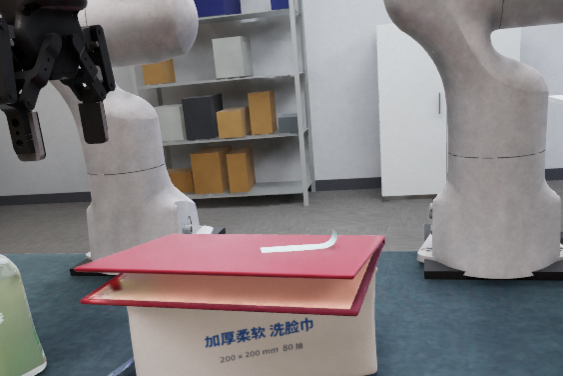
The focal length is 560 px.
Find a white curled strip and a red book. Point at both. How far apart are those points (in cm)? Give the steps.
White curled strip: at (265, 249), depth: about 46.5 cm
Red book: at (347, 274), depth: about 37.1 cm
Difference across the image: about 5.8 cm
Depth difference = 46.5 - 37.1 = 9.4 cm
Total distance = sqrt(difference across the image^2 + depth difference^2) = sqrt(5.8^2 + 9.4^2) = 11.0 cm
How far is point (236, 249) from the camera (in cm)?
47.9
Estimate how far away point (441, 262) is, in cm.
70.8
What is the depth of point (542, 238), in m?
0.663
